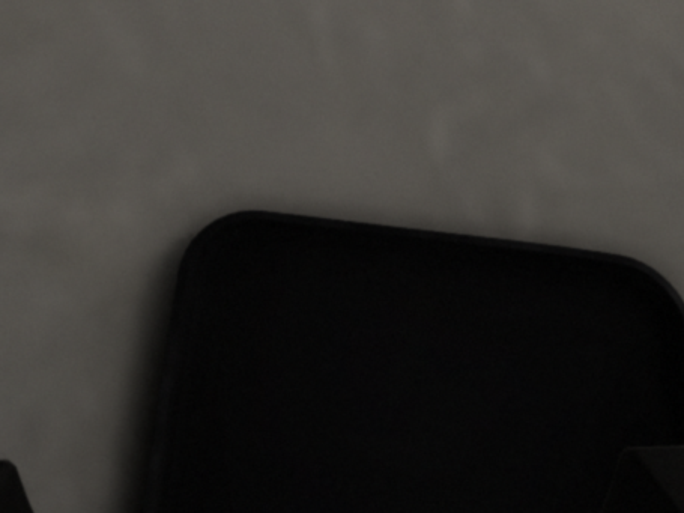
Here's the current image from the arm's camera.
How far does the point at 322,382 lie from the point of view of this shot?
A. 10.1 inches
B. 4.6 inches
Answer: A. 10.1 inches
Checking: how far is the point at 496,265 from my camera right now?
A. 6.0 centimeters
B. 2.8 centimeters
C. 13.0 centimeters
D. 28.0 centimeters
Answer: D. 28.0 centimeters
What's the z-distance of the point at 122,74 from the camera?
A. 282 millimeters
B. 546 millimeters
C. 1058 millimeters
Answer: A. 282 millimeters
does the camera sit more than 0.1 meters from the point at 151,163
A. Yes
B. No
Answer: A. Yes
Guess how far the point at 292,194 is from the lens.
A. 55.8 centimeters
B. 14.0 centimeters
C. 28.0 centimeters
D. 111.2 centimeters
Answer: C. 28.0 centimeters
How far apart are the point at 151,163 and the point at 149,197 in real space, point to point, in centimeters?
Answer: 1.5 centimeters
